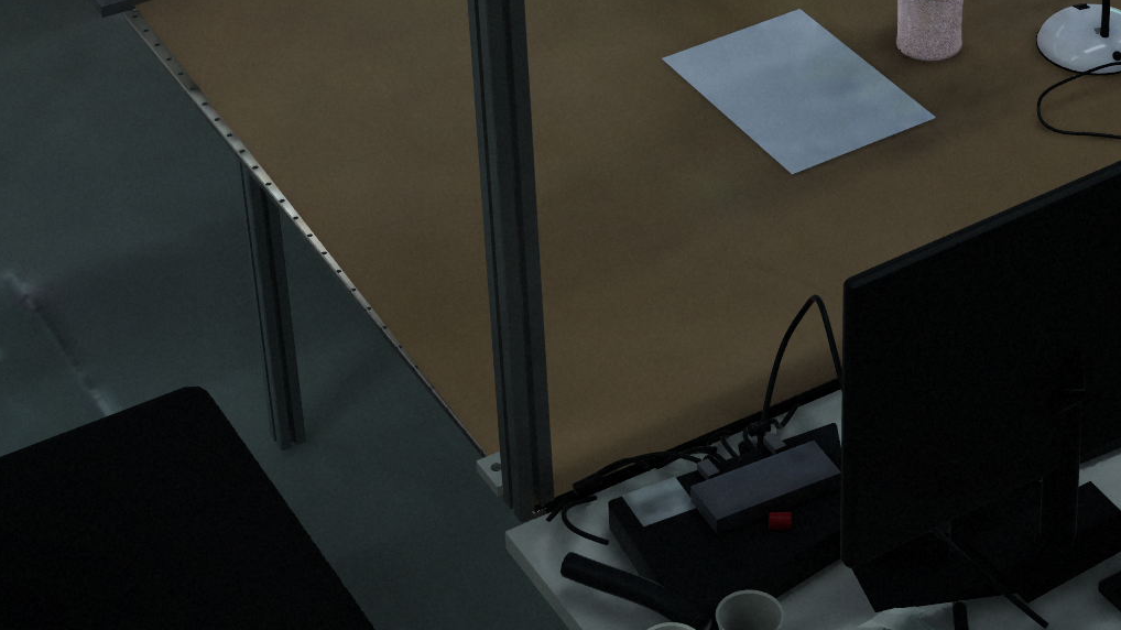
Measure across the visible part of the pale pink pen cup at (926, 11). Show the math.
Physical size ≈ 8.1 cm
Edges: (897, 11), (962, 11)
Apparent size = 962 - 897 = 65 px
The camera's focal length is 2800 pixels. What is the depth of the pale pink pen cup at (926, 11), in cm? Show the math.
Distance from the camera = focal length · physical size / apparent size = 2800 · 8.1 / 65 = 348.9 cm
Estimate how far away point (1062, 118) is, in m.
3.423
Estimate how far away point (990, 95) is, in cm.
347.1
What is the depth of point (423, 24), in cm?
365.6
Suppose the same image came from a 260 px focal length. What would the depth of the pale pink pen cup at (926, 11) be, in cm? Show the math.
Distance from the camera = focal length · physical size / apparent size = 260 · 8.1 / 65 = 32.4 cm
